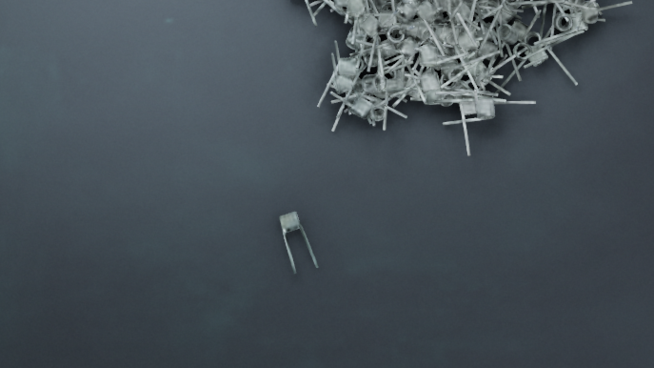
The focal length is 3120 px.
Depth to the point at column 356, row 114, please.
[A] 79.9 cm [B] 53.4 cm
Answer: A
Find the distance between the point at column 387, row 61 and the camera.
[A] 79.7 cm [B] 288.0 cm [C] 187.7 cm [D] 122.3 cm
Answer: A
From this vantage point, how far off is the point at column 363, row 88?
[A] 41.9 cm [B] 79.6 cm
Answer: B
